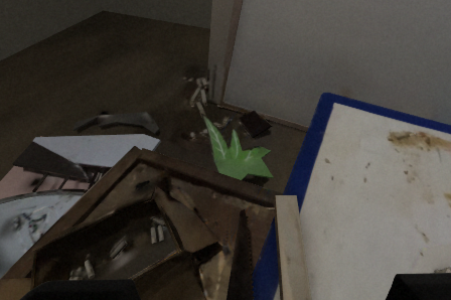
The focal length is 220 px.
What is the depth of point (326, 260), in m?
0.24
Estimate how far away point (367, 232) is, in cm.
26.5
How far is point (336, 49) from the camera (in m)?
0.83
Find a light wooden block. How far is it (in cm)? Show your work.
Pixel: (287, 257)
Opposite edges: (278, 264), (306, 261)
Size in pixels = √((306 − 278)² + (264 − 261)²) = 28 px
Real size ≈ 2.9 cm
Distance = focal length × real size / size in pixels = 220 × 2.9 / 28 = 22.8 cm
